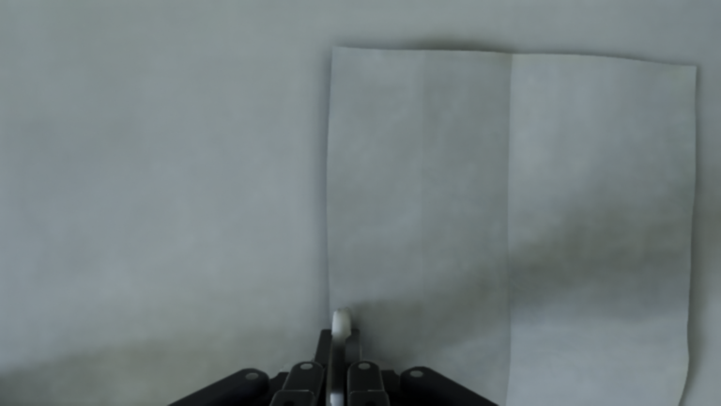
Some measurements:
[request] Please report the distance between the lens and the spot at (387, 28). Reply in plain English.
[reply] 20.1 centimetres from the camera.
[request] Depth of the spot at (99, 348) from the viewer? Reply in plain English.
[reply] It's roughly 21.7 centimetres from the lens.
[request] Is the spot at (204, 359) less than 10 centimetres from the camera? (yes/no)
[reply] No.
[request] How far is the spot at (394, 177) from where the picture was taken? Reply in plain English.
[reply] Roughly 19.2 centimetres from the viewpoint.
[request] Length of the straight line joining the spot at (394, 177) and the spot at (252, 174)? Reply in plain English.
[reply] I get 7.3 centimetres.
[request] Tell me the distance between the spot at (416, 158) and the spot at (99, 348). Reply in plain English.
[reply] 19.4 centimetres
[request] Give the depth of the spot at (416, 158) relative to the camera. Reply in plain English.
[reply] Depth: 19.3 centimetres.
